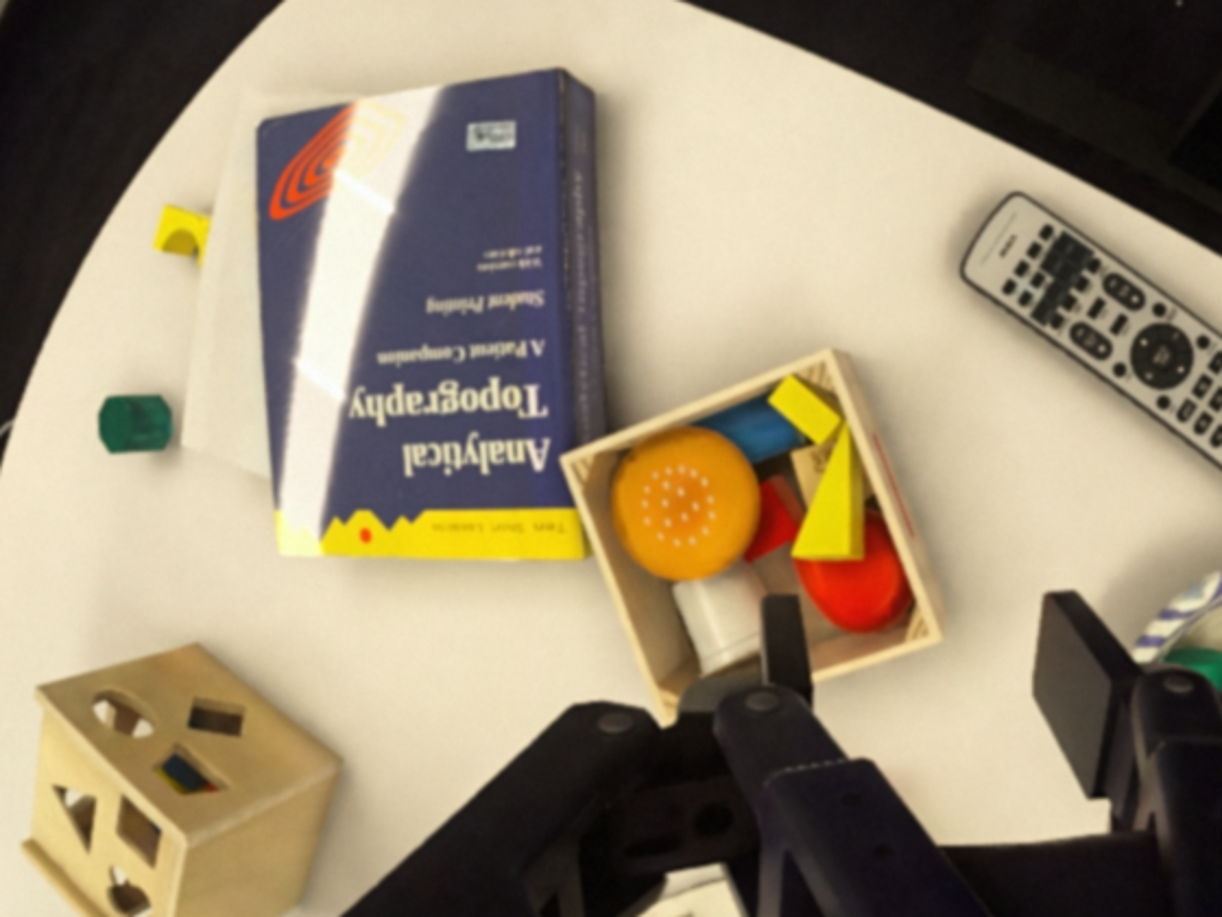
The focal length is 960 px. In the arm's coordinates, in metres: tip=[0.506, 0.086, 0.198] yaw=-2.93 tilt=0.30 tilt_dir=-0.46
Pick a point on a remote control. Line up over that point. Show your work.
Remote control: pixel (1085, 317)
Going straight down, the gripper lands at: (955, 487)
Offset right in the picture ≈ 0.058 m
Offset up in the picture ≈ 0.079 m
Picture right, in the arm's axes = (cos(yaw), sin(yaw)) = (cos(-2.93), sin(-2.93)) = (-0.978, -0.210)
Picture up, in the arm's axes = (-sin(yaw), cos(yaw)) = (0.210, -0.978)
Move = offset right · picture right + offset up · picture up = 0.058 · (-0.978, -0.210) + 0.079 · (0.210, -0.978) = (-0.040, -0.089) m
Goal = tip + move = (0.506, 0.086) + (-0.040, -0.089) = (0.466, -0.003) m
Length of the move = √((-0.040)² + (-0.089)²) = 0.098 m
Lined up before moving (within 0.02 m)? 0.098 ≥ 0.02, so no
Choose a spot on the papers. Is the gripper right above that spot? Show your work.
Papers: pixel (236, 413)
Going straight down, the gripper lands at: (955, 487)
Offset right in the picture ≈ -0.382 m
Offset up in the picture ≈ 0.027 m
Picture right, in the arm's axes = (cos(yaw), sin(yaw)) = (cos(-2.93), sin(-2.93)) = (-0.978, -0.210)
Picture up, in the arm's axes = (-sin(yaw), cos(yaw)) = (0.210, -0.978)
Move = offset right · picture right + offset up · picture up = -0.382 · (-0.978, -0.210) + 0.027 · (0.210, -0.978) = (0.379, 0.054) m
Goal = tip + move = (0.506, 0.086) + (0.379, 0.054) = (0.885, 0.140) m
Length of the move = √(0.379² + 0.054²) = 0.383 m
Lined up (within 0.02 m)? 0.383 ≥ 0.02, so no
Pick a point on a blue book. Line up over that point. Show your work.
Blue book: pixel (387, 201)
Going straight down, the gripper lands at: (955, 487)
Offset right in the picture ≈ -0.279 m
Offset up in the picture ≈ 0.138 m
Picture right, in the arm's axes = (cos(yaw), sin(yaw)) = (cos(-2.93), sin(-2.93)) = (-0.978, -0.210)
Picture up, in the arm's axes = (-sin(yaw), cos(yaw)) = (0.210, -0.978)
Move = offset right · picture right + offset up · picture up = -0.279 · (-0.978, -0.210) + 0.138 · (0.210, -0.978) = (0.302, -0.076) m
Goal = tip + move = (0.506, 0.086) + (0.302, -0.076) = (0.808, 0.010) m
Length of the move = √(0.302² + (-0.076)²) = 0.311 m
Lined up before moving (within 0.02 m)? 0.311 ≥ 0.02, so no
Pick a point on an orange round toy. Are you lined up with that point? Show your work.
Orange round toy: pixel (684, 487)
Going straight down, the gripper lands at: (955, 487)
Offset right in the picture ≈ -0.116 m
Offset up in the picture ≈ 0.001 m
Picture right, in the arm's axes = (cos(yaw), sin(yaw)) = (cos(-2.93), sin(-2.93)) = (-0.978, -0.210)
Picture up, in the arm's axes = (-sin(yaw), cos(yaw)) = (0.210, -0.978)
Move = offset right · picture right + offset up · picture up = -0.116 · (-0.978, -0.210) + 0.001 · (0.210, -0.978) = (0.114, 0.023) m
Goal = tip + move = (0.506, 0.086) + (0.114, 0.023) = (0.620, 0.109) m
Length of the move = √(0.114² + 0.023²) = 0.116 m
Lined up (within 0.02 m)? 0.116 ≥ 0.02, so no
